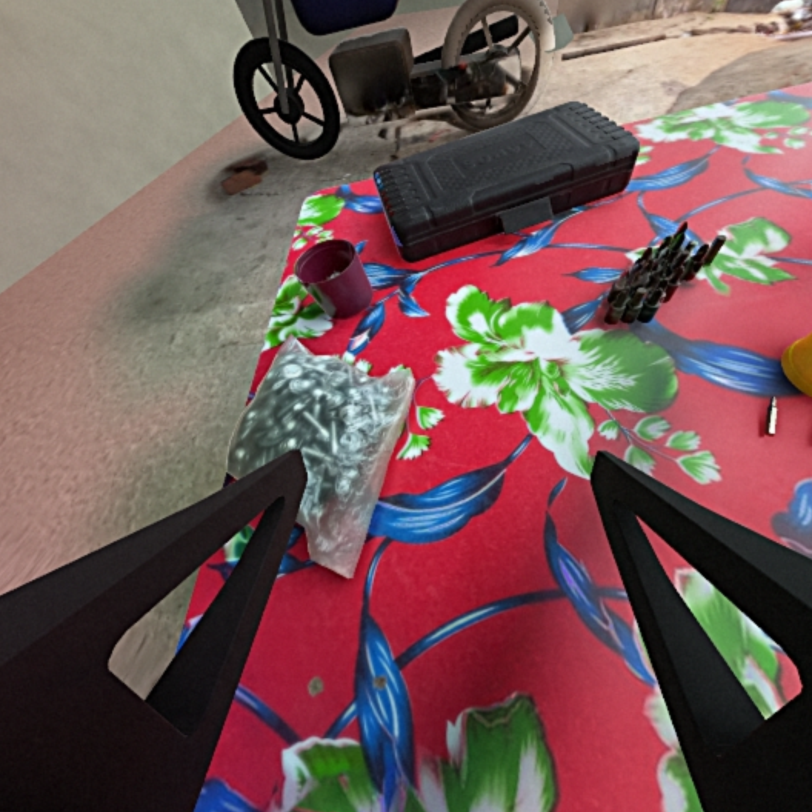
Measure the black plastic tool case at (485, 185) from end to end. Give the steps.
True size ≈ 24.3 cm
Opposite edges: (386, 219), (633, 136)
Apparent size = sqrt((633 - 386)^2 + (219 - 136)^2) = 261 px
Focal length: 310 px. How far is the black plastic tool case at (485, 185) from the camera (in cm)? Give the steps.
Depth = focal length * true size / apparent size = 310 * 24.3 / 261 = 28.9 cm
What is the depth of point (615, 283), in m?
0.24
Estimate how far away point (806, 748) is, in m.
0.04
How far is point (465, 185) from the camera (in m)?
0.29
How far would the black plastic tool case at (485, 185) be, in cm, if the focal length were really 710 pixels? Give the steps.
Depth = focal length * true size / apparent size = 710 * 24.3 / 261 = 66.1 cm
